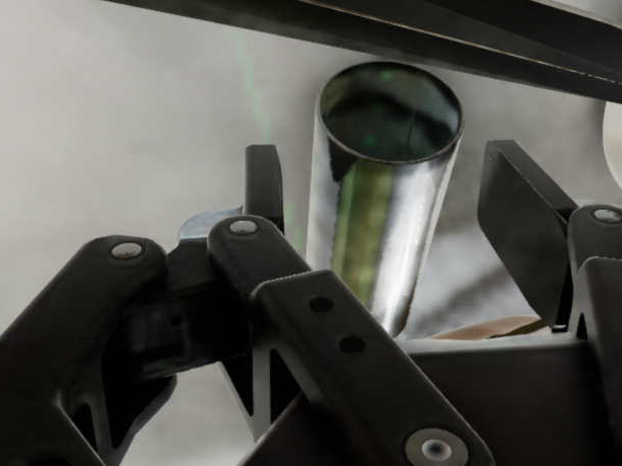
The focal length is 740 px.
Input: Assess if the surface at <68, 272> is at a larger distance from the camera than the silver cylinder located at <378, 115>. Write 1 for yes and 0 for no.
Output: 0
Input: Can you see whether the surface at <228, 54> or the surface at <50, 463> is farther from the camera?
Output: Farther: the surface at <228, 54>
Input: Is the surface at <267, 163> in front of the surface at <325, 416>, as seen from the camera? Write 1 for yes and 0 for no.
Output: 0
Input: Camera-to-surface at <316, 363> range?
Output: That's 8.5cm.
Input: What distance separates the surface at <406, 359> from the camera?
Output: The surface at <406, 359> sits about 8.5cm away.
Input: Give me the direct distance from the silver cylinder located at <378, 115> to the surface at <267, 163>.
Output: Roughly 4.3cm in a straight line.
